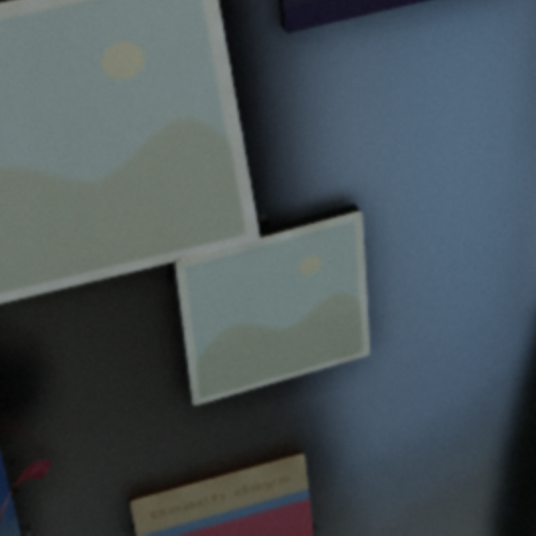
[request] Looking at the picture, what's the actual width of the small card magnet at (x=262, y=309)? Tell me briefly.
[reply] The estimated width of the small card magnet at (x=262, y=309) is 6.1 cm.
[request] Need depth of the small card magnet at (x=262, y=309) from the camera. Tell me briefly.
[reply] The small card magnet at (x=262, y=309) is at a depth of 51.0 cm.
[request] i need the depth for the landscape picture magnet at (x=62, y=101)
Tell me briefly.
[reply] The landscape picture magnet at (x=62, y=101) has a depth from the camera of 45.8 cm.
